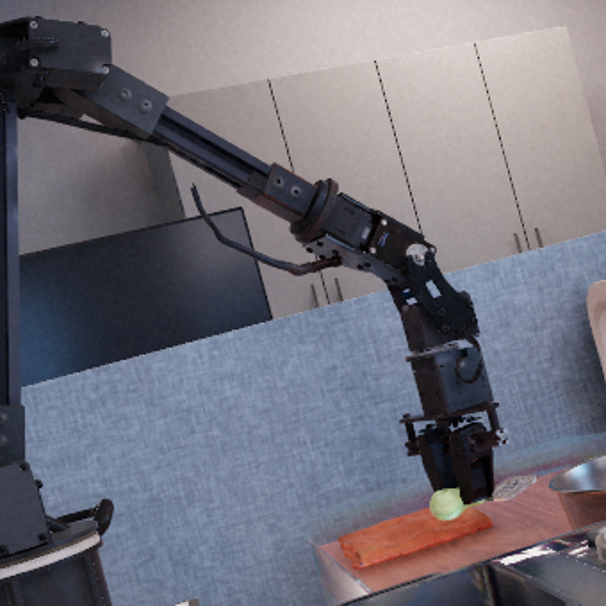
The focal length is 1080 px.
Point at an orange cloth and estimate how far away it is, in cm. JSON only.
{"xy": [423, 532], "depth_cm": 78.5}
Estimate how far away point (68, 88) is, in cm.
64.4
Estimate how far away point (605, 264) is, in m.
1.001
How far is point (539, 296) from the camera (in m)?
1.000
